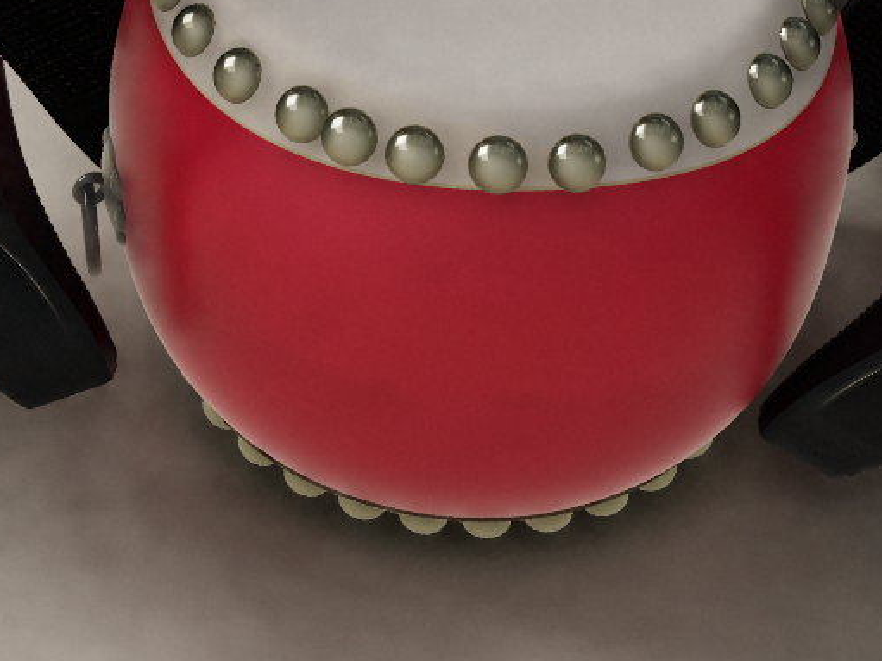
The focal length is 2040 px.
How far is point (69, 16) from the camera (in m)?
0.43
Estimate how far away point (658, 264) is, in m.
0.33
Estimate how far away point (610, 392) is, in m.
0.34
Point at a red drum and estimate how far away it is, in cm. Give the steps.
Position in the image: (513, 61)
Edge pixels: (116, 43), (831, 243)
Size in pixels = √((831 - 116)² + (243 - 43)²) = 742 px
Physical size ≈ 13.0 cm
Depth = focal length · physical size / size in pixels = 2040 · 13.0 / 742 = 35.7 cm
